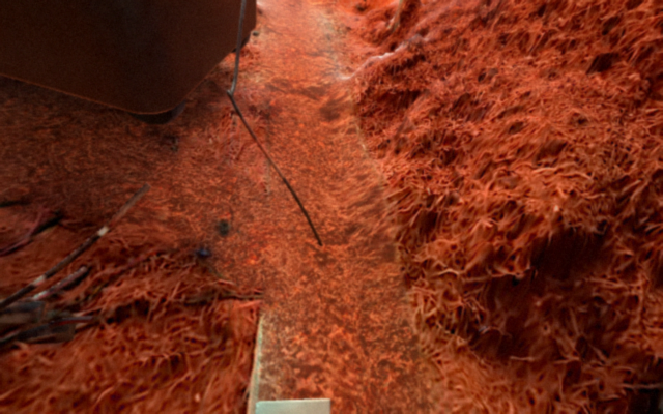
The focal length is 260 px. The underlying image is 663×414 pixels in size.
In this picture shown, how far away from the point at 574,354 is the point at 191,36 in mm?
821

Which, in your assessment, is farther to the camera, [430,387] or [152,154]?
[152,154]

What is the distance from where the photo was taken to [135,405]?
1.038 ft

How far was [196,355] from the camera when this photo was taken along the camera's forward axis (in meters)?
0.352

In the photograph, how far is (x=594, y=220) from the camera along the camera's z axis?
0.361 metres

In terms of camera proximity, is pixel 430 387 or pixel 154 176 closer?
pixel 430 387

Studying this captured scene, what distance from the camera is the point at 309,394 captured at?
1.238 ft

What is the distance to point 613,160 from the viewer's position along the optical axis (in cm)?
38.0

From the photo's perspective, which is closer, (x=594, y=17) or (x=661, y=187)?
(x=661, y=187)

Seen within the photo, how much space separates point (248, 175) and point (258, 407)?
1.371 ft

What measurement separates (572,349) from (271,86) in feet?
2.996

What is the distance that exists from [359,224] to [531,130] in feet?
1.129

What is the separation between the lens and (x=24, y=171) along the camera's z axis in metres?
0.476

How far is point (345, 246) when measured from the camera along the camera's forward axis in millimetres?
537

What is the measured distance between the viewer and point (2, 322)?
322mm

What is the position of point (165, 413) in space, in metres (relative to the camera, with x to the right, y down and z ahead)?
(-0.204, 0.253, 0.315)

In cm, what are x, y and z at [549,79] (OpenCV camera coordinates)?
(42.0, -24.6, 49.6)
